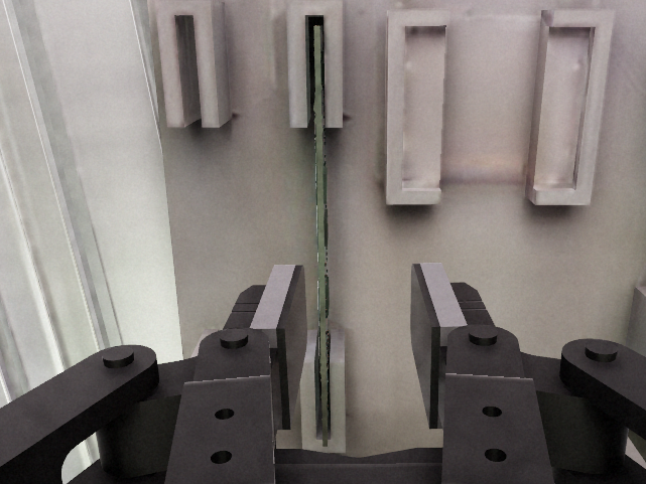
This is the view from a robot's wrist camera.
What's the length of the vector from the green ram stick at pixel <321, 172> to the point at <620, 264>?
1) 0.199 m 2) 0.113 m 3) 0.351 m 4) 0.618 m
2
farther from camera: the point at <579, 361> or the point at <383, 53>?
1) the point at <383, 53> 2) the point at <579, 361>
1
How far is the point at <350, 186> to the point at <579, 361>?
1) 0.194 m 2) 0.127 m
2
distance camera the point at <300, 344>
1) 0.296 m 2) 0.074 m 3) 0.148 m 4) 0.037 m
3
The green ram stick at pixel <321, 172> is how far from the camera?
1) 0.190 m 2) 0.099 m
1
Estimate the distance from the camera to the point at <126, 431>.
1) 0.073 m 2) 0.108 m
2
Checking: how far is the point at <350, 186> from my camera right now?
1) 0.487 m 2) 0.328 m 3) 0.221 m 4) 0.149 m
3
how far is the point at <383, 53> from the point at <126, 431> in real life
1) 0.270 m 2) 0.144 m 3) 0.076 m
2
